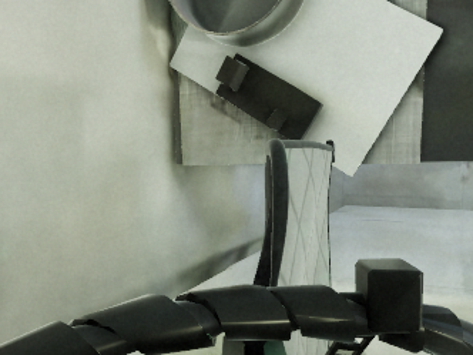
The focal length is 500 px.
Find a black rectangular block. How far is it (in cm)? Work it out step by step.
Location: (281, 113)
Endpoints: (219, 69), (311, 124)
Size in pixels = √((311 - 219)² + (124 - 69)²) = 107 px
True size ≈ 13.4 cm
Distance from the camera = focal length · true size / size in pixels = 500 · 13.4 / 107 = 62.6 cm
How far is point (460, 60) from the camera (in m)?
0.592
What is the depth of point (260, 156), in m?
0.685
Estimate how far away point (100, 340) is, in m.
0.083
